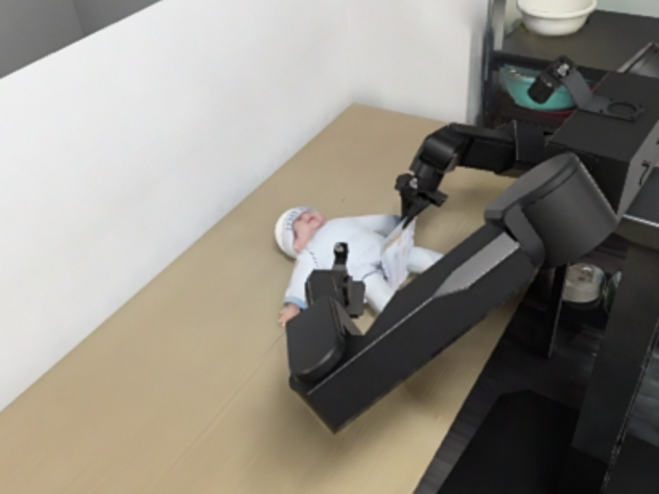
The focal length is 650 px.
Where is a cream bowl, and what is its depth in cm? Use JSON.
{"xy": [565, 16], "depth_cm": 179.1}
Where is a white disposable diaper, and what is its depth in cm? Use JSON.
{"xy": [393, 255], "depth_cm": 138.6}
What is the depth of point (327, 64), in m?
2.004
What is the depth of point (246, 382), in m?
1.306
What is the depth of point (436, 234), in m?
1.623
